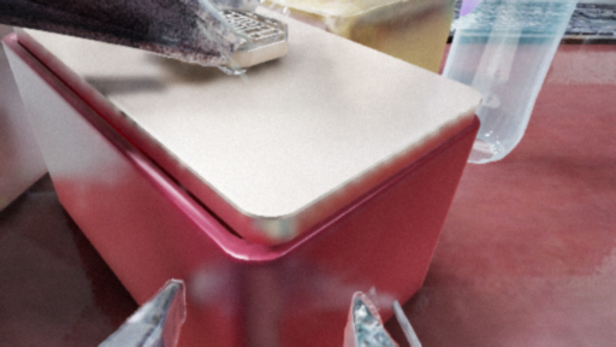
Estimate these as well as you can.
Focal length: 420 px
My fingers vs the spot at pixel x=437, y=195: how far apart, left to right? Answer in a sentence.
The side-to-side move that centers the gripper on the spot at pixel x=437, y=195 is 5.1 centimetres to the right.

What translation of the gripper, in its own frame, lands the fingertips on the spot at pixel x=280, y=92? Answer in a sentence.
I can touch the spot at pixel x=280, y=92 with my fingertips by moving 0.2 centimetres to the right, 4.6 centimetres up and 3.6 centimetres forward.

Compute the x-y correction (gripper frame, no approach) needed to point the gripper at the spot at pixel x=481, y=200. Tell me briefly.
You'd move 10.4 centimetres to the right and 3.8 centimetres down.

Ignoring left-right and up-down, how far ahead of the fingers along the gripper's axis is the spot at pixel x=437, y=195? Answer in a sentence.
Counting only the direction the gripper points, the spot at pixel x=437, y=195 is ahead of the jaw tips by 3.5 centimetres.

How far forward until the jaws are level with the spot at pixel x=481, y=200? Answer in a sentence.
Counting only the direction the gripper points, the spot at pixel x=481, y=200 is ahead of the jaw tips by 11.8 centimetres.

